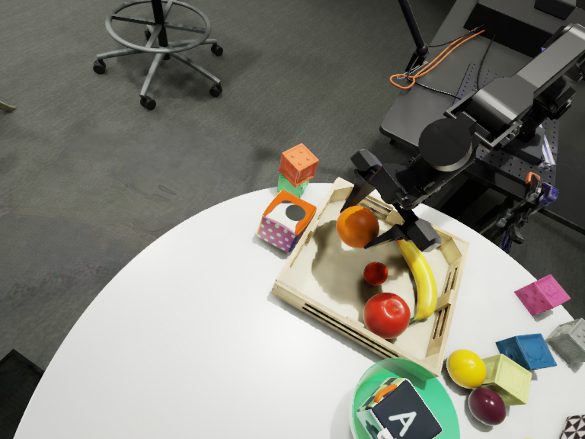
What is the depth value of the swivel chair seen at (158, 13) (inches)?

Estimated at 66.7 inches.

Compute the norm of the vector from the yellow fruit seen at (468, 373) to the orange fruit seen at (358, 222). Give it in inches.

11.9 inches or so.

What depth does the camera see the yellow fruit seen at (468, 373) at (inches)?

20.7 inches, roughly.

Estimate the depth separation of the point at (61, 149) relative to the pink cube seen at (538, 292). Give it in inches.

Roughly 37.4 inches.

